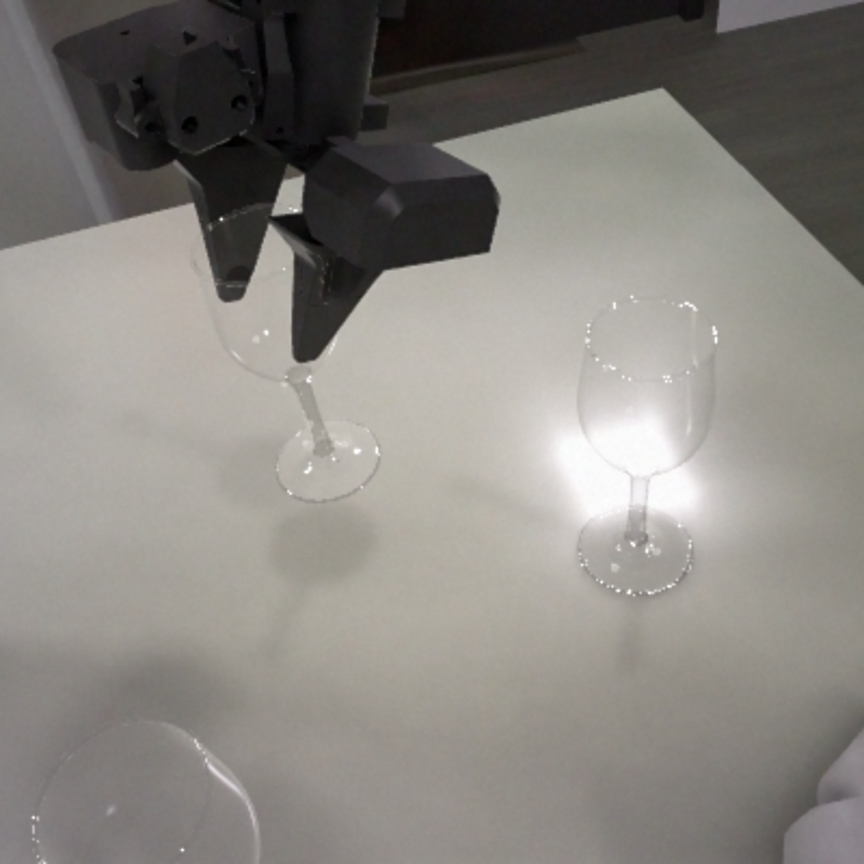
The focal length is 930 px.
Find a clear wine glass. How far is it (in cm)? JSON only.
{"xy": [329, 463], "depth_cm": 47.6}
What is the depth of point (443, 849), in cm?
37.4
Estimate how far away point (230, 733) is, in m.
0.420
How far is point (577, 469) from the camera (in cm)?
50.4
